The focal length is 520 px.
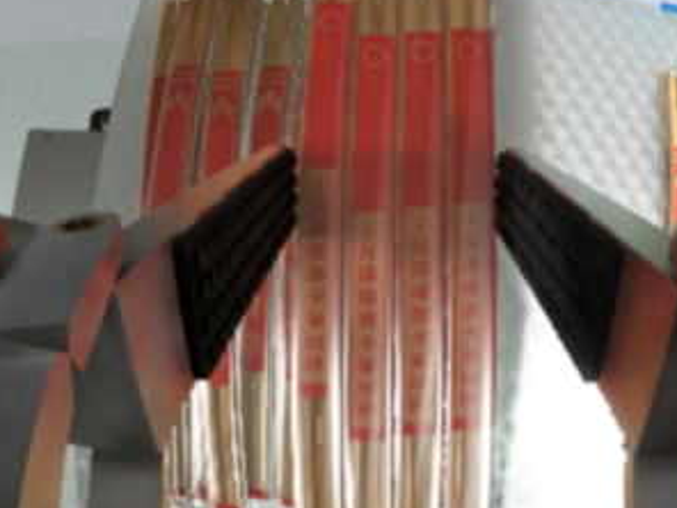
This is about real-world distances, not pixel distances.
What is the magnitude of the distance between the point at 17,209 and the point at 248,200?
1.055 m

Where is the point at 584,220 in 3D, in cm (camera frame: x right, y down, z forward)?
(3.5, -0.5, 6.7)

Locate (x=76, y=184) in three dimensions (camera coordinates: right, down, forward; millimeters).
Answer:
(-509, -126, 907)

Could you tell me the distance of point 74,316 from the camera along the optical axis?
3.2 cm

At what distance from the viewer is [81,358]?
3.3 cm

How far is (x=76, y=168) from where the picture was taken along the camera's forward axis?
2.986 ft

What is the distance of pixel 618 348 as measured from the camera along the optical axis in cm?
5.7

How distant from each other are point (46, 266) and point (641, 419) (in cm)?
6.3

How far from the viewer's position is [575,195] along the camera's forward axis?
0.077m

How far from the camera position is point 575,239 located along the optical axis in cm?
6.7

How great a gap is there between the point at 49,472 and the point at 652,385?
5.5 centimetres

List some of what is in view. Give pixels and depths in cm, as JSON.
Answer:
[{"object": "chopstick packet", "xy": [188, 106], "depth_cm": 17.2}]

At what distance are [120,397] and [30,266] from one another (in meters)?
0.019

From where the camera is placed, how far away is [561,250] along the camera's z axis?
7.5 centimetres

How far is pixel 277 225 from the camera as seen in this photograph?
109mm
